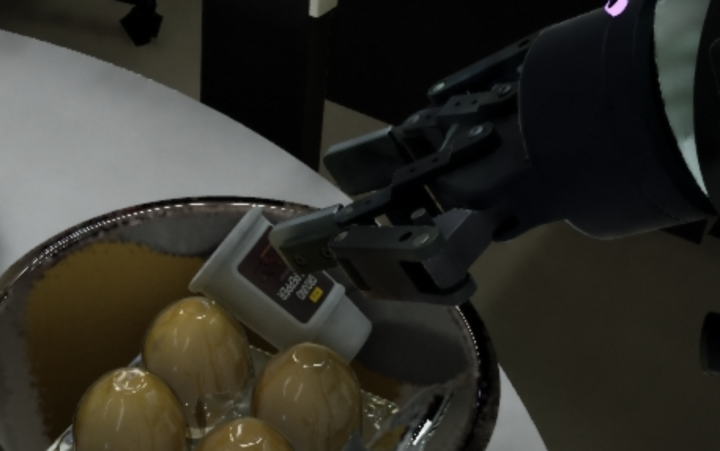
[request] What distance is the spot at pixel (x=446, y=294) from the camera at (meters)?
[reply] 0.45
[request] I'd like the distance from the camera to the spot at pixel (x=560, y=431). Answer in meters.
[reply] 1.64
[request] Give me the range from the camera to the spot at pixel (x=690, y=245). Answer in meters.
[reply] 1.95
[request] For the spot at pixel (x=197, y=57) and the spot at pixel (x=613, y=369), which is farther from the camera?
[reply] spot at pixel (x=197, y=57)
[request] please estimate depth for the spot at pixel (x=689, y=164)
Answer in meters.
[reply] 0.41
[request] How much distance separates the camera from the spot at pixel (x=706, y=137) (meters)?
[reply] 0.39
